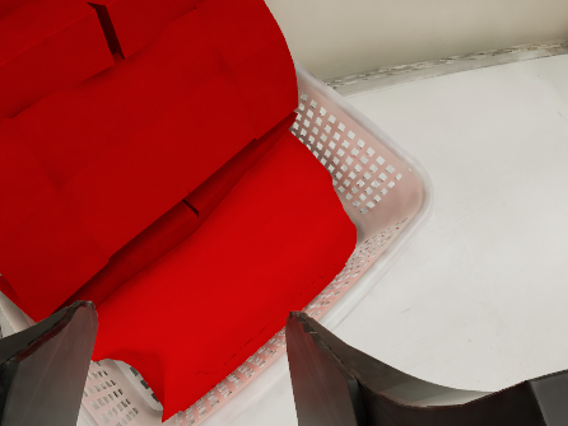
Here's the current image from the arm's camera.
I need to know whether the white plastic basket at (414, 192) is less than 60 centimeters from the hand's fingertips.
A. No
B. Yes
Answer: B. Yes
What left-right shift would put the TCP in line with the spot at (308, 299)?
A. 8.1 centimeters to the left
B. 8.1 centimeters to the right
Answer: B. 8.1 centimeters to the right
Test item: indicate whether the spot at (31, 19) is located left or right of the gripper.
A. left
B. right
Answer: A. left
